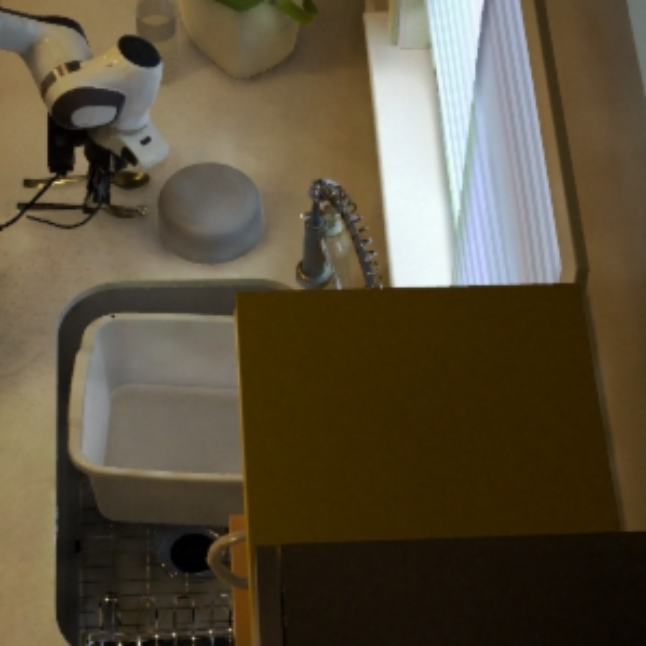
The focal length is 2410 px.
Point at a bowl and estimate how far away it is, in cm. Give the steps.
Location: (223, 225)
Edge pixels: (156, 212), (263, 212)
Size in pixels = 263 - 156 = 107 px
True size ≈ 16.9 cm
Distance from the camera = focal length × true size / size in pixels = 2410 × 16.9 / 107 = 380.6 cm
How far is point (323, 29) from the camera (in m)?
4.15
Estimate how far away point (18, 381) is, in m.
3.64
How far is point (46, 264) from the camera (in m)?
3.78
